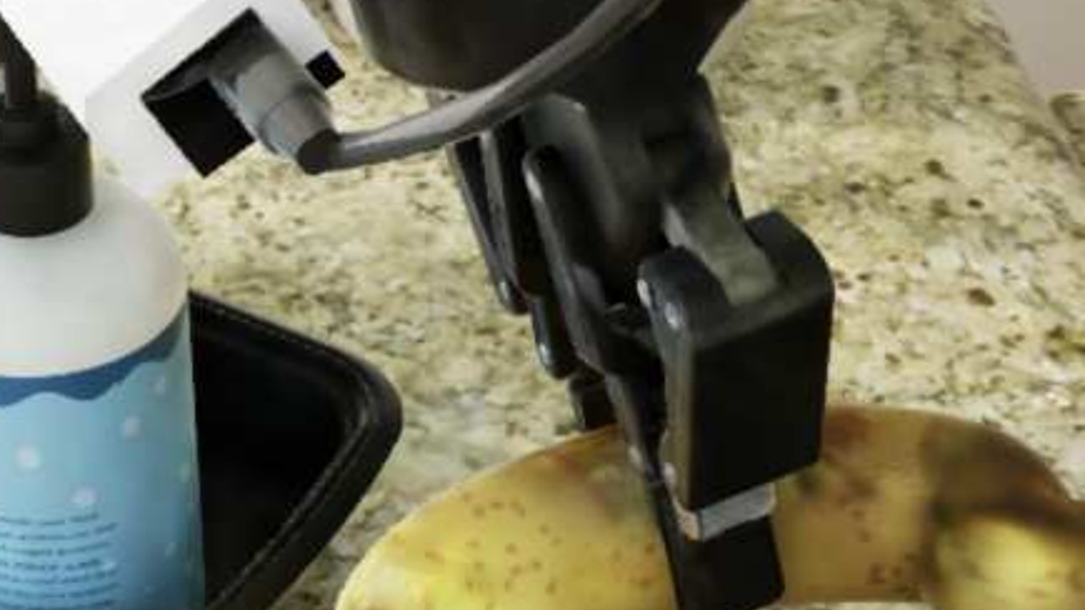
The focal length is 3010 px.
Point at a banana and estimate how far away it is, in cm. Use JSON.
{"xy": [498, 596], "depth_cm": 56.4}
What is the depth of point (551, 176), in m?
0.533
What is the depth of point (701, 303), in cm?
49.7
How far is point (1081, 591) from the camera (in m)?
0.561
